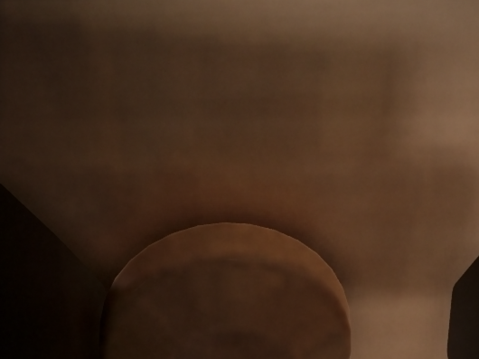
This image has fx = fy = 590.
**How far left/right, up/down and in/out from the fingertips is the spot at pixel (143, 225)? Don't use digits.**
left two centimetres, then up one centimetre, then forward one centimetre

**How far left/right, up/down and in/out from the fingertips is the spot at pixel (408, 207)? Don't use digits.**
right two centimetres, then up one centimetre, then forward two centimetres

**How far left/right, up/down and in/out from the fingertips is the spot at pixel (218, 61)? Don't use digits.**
left one centimetre, then up four centimetres, then forward one centimetre

